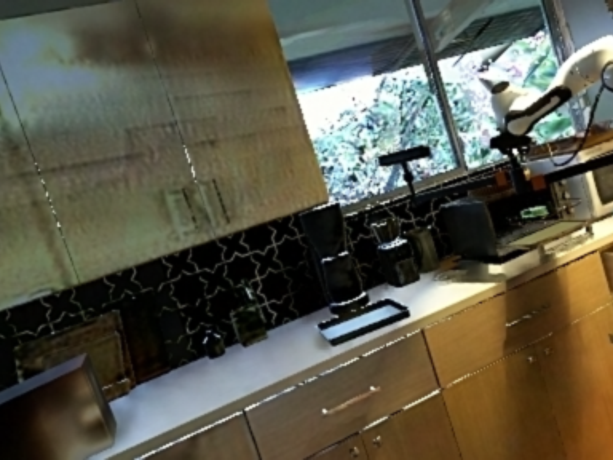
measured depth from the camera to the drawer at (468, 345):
5.8 feet
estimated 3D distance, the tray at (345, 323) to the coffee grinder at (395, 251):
1.4 feet
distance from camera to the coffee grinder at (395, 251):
7.1 feet
